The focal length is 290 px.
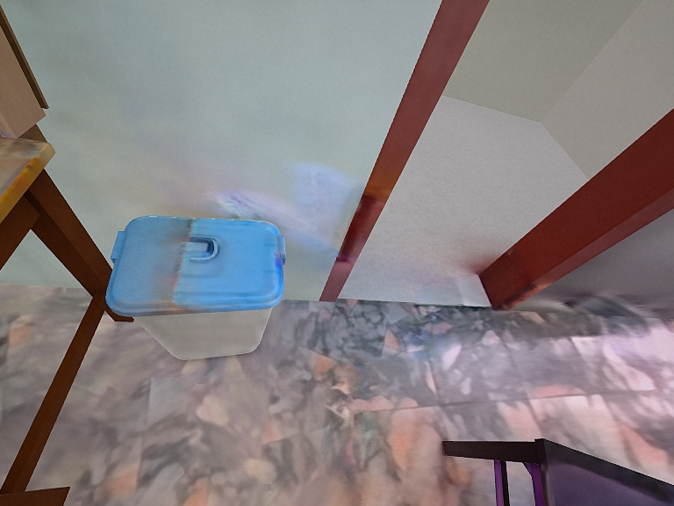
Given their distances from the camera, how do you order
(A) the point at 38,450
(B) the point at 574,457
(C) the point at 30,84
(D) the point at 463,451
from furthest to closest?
(D) the point at 463,451 → (A) the point at 38,450 → (B) the point at 574,457 → (C) the point at 30,84

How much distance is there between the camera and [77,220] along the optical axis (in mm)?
635

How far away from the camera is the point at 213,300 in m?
0.590

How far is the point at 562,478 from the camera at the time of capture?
54.9 cm

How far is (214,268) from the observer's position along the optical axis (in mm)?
628

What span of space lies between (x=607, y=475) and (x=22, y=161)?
1205 mm

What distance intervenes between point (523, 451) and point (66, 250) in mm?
1093

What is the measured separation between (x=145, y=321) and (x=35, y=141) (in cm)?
35.6

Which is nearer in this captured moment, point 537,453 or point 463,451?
point 537,453

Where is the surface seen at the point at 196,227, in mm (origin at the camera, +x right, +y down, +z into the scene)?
(-323, -59, 673)

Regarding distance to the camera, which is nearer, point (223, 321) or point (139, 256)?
point (139, 256)

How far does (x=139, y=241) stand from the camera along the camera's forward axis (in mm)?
619

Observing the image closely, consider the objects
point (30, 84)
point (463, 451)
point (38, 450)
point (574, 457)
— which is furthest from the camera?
point (463, 451)

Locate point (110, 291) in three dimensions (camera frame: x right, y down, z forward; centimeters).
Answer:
(-42.4, 7.1, 55.9)

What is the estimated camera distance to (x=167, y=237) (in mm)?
640

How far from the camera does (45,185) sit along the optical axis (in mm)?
537

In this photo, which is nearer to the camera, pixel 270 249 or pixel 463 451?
pixel 270 249

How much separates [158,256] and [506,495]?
95.8cm

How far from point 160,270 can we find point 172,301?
0.076 m

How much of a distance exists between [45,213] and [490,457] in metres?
1.115

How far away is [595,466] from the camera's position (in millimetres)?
576

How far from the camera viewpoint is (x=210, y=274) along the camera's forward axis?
0.618m

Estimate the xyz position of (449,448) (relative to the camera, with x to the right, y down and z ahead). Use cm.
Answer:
(35.7, 62.3, 90.3)
